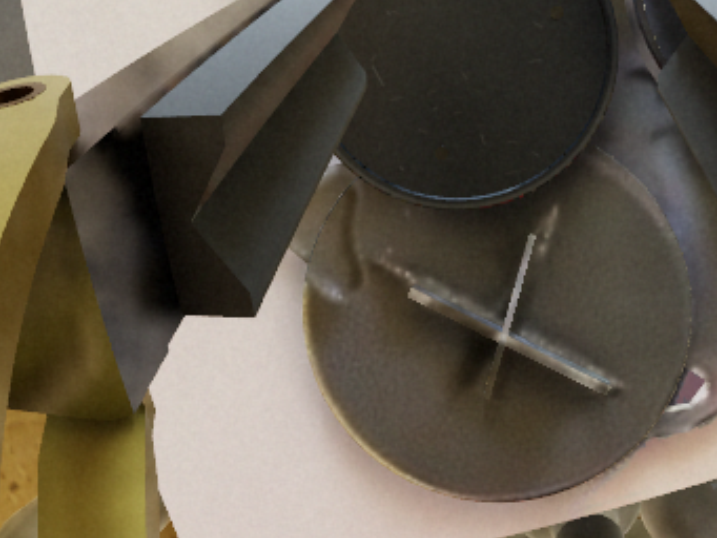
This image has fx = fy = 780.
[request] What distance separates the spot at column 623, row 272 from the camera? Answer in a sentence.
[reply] From where the picture was taken, the spot at column 623, row 272 is about 181 millimeters away.
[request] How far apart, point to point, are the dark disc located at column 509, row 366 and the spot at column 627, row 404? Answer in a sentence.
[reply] From the dark disc located at column 509, row 366 to the spot at column 627, row 404 it is 31 millimeters.
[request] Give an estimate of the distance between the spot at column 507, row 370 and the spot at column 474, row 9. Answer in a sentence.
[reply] The estimated distance from the spot at column 474, row 9 to the spot at column 507, row 370 is 88 millimeters.
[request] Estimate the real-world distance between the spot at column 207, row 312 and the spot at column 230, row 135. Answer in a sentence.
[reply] The segment joining the spot at column 207, row 312 and the spot at column 230, row 135 has a length of 18 millimeters.
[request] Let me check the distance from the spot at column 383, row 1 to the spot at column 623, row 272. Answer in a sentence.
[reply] Between the spot at column 383, row 1 and the spot at column 623, row 272, the distance is 86 millimeters.
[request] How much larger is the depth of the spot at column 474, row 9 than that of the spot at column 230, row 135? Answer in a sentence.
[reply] Seen from the camera, the spot at column 474, row 9 lies further off than the spot at column 230, row 135 by about 101 millimeters.
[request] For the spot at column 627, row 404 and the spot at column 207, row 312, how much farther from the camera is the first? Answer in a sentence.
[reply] The distance from the camera to the spot at column 627, row 404 minus the distance to the spot at column 207, row 312 comes out to 111 millimeters.
